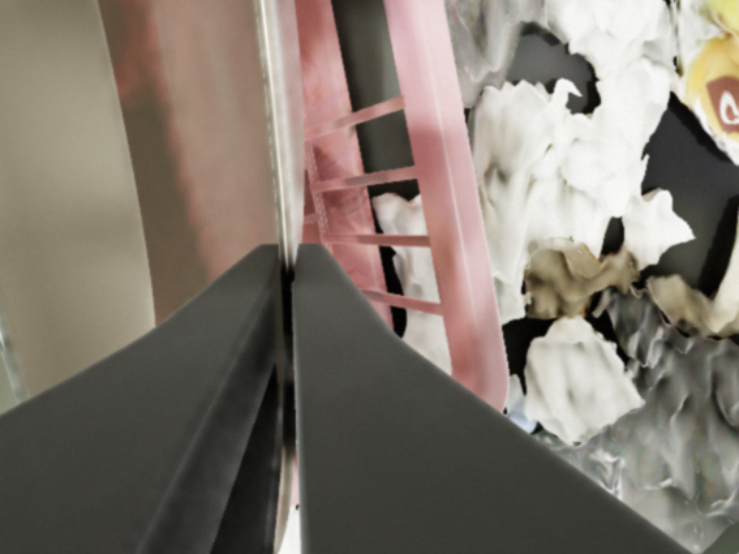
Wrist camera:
**How far forward until the jaws are level with the tissue at pixel column 598, row 154? Answer in inches. Use a full sentence.**
Along where the gripper points, the separation between its tips and the tissue at pixel column 598, row 154 is 10 in.

**How far forward until the jaws are level with the brown paper wad at pixel column 558, row 262? Answer in inches. Use a full sentence.**
Along where the gripper points, the separation between its tips and the brown paper wad at pixel column 558, row 262 is 8 in.

**How far forward until the jaws are level with the pink plastic dish rack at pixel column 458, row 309? Answer in inches. Use a full sentence.**
Along where the gripper points, the separation between its tips and the pink plastic dish rack is 4 in.

**What side-to-side motion aligns the claw with the brown paper wad at pixel column 558, row 262? Answer in inches. Use a full sentence.**
For the fingers to line up with the brown paper wad at pixel column 558, row 262, the hand should shift 5 in right.

**quick check: the tissue at pixel column 598, row 154 left or right of the tool tip
Use a full sentence.**
To center on the tissue at pixel column 598, row 154, the arm must translate right.

**What lateral correction lines the TCP up with the pink plastic dish rack? Answer in inches. Use a full sentence.**
In the left-right direction, the pink plastic dish rack is displaced from the claw by 2 in right.

